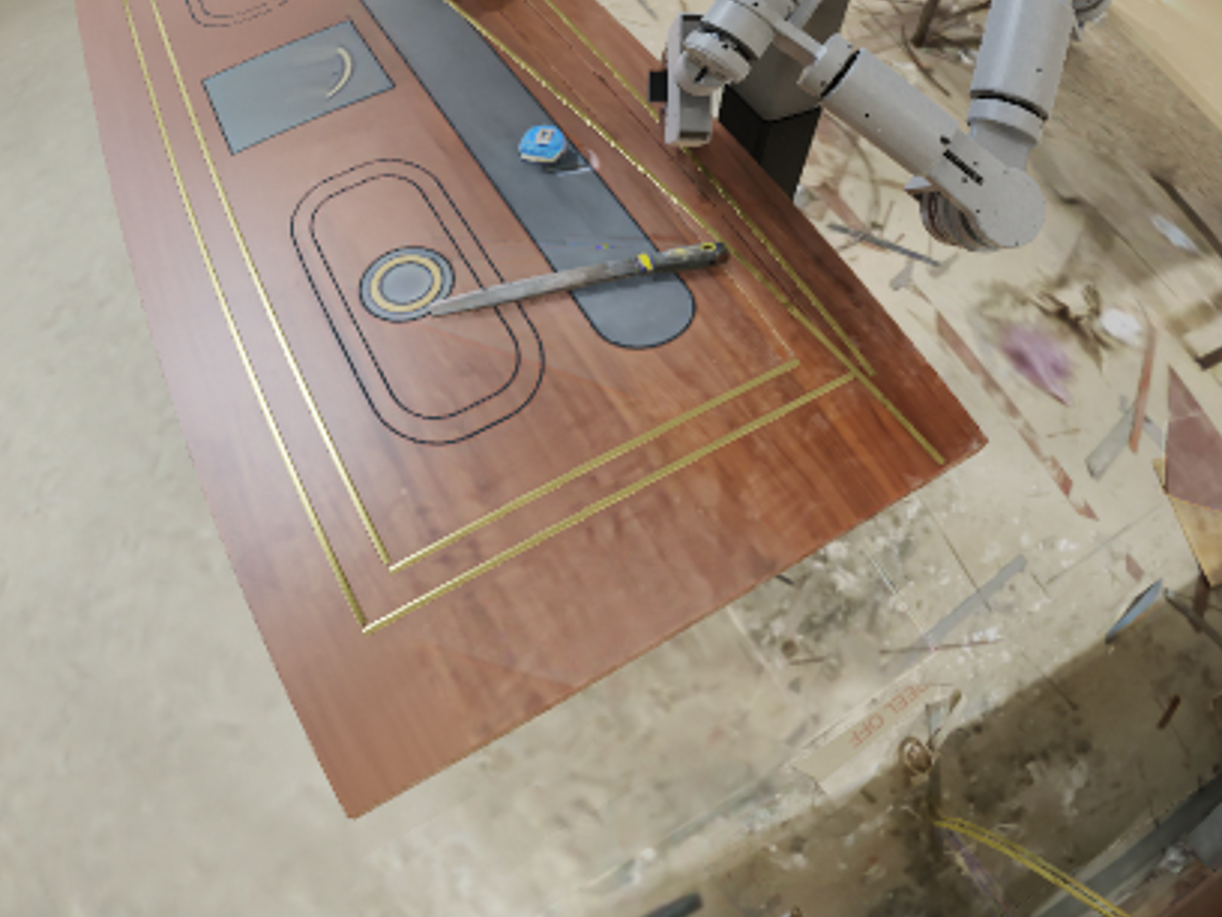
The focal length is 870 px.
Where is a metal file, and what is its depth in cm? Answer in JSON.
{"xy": [693, 262], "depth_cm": 105.8}
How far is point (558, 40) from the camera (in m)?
1.235
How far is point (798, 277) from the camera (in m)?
1.089
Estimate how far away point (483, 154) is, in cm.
112.1
